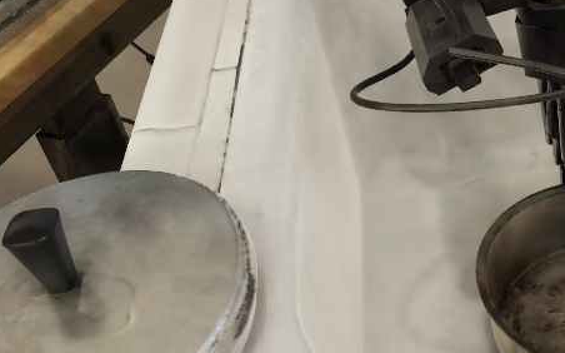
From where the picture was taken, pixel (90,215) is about 37 cm away.
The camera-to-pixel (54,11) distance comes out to 101 cm.
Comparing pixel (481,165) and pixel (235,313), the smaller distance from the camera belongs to pixel (235,313).
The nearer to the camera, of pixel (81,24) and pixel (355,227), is pixel (355,227).
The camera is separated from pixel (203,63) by 50 cm.
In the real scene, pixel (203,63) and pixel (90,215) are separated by 16 cm, point to point.
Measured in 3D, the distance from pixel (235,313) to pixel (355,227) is 28 cm.
